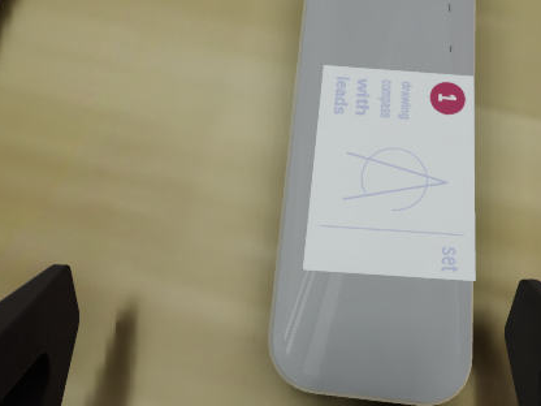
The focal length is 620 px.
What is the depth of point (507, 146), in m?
0.160
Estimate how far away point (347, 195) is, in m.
0.138
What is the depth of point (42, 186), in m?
0.158
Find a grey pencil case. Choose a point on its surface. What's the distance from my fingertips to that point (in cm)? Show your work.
Where the fingertips would meet: at (293, 297), depth ≈ 11.1 cm
Grey pencil case: at (366, 42), depth ≈ 15.0 cm
Ahead = object depth - fingertip depth = 15.0 - 11.1 = 3.9 cm
Right of the fingertips ≈ 1.9 cm
Down from the fingertips ≈ -5.3 cm
Distance = √(ahead² + right² + down²) = √(3.9² + 1.9² + (-5.3)²) = 6.8 cm
